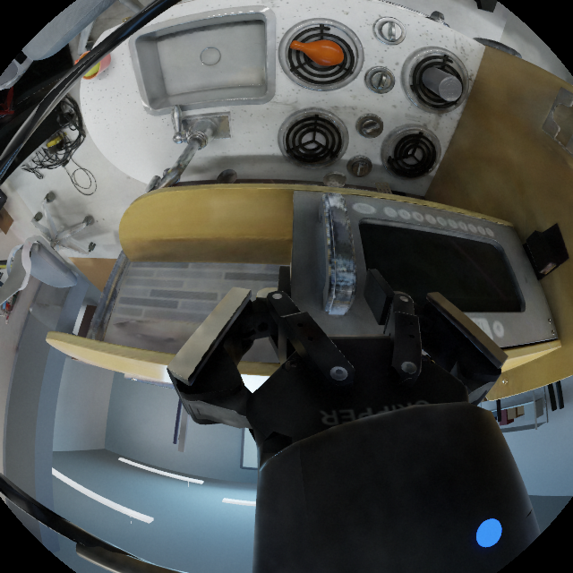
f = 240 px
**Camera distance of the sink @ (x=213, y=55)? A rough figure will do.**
30 centimeters.

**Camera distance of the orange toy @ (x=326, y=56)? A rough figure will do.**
23 centimeters.

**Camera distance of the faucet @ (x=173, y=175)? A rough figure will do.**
29 centimeters.

